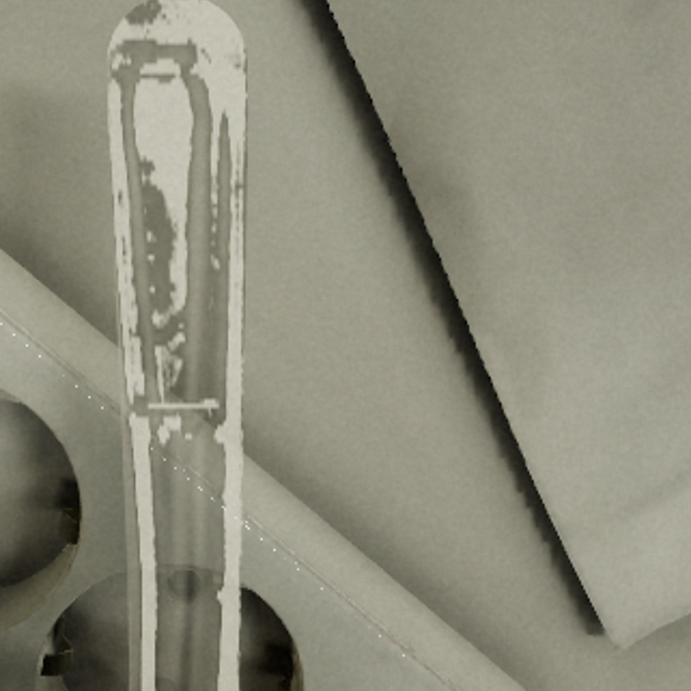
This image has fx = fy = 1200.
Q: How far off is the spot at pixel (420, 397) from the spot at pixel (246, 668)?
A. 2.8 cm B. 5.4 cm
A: B
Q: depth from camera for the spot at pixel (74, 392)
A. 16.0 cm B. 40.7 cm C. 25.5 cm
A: A
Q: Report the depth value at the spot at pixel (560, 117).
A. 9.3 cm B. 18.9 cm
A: B
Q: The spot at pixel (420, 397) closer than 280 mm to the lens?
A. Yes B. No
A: A
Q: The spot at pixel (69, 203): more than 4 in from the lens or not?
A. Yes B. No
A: A
